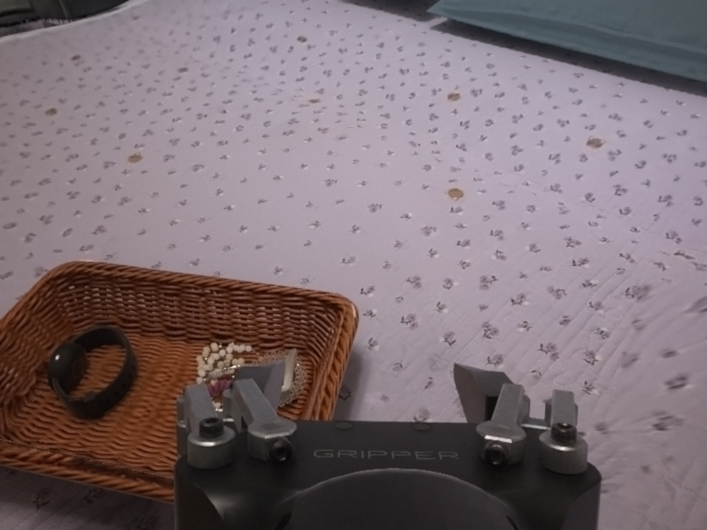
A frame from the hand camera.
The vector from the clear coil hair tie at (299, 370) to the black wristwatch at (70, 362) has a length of 7.5 inches.
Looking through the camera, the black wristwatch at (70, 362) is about 17.5 inches away.
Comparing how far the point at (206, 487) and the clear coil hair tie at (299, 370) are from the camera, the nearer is the point at (206, 487).
